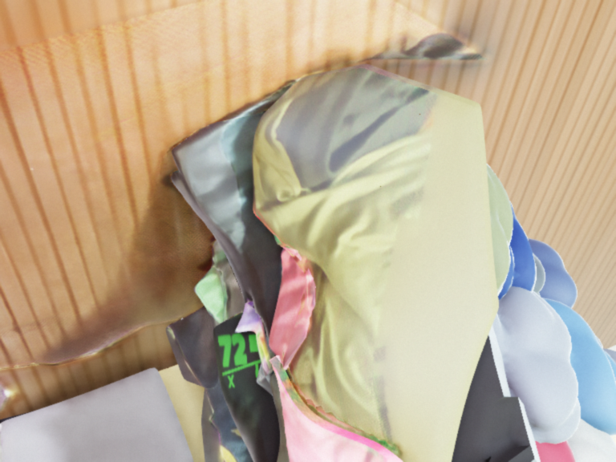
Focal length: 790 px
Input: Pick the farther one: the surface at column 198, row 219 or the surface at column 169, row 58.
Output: the surface at column 198, row 219
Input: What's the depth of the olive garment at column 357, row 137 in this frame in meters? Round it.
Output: 0.85 meters
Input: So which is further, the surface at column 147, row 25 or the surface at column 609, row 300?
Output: the surface at column 609, row 300
